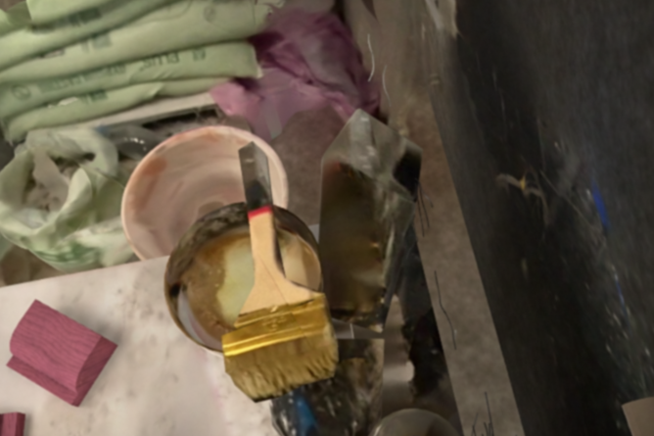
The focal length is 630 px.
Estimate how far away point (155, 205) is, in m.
1.064
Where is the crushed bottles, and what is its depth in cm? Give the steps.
Location: (354, 210)
Endpoints: (319, 214), (412, 226)
Size in pixels = sqrt((412 - 319)^2 + (226 - 214)^2) = 94 px
Actual size ≈ 10.2 cm
Distance = focal length * actual size / size in pixels = 630 * 10.2 / 94 = 68.4 cm
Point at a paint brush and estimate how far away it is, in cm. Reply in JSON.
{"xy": [275, 356], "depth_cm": 54.1}
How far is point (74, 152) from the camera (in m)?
1.525
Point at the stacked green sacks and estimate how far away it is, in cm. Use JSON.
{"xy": [117, 51], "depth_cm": 139.5}
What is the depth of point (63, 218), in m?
1.357
